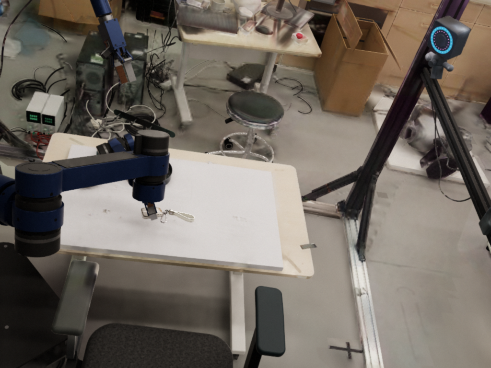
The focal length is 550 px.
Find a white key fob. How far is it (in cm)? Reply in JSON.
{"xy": [184, 216], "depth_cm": 185.4}
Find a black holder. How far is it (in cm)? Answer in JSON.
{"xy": [132, 118], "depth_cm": 200.3}
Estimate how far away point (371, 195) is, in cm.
291.8
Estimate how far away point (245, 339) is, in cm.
237.5
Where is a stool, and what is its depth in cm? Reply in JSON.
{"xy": [265, 107], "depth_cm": 292.8}
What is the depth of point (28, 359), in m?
1.694
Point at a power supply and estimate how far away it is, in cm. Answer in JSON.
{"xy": [52, 116], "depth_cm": 296.4}
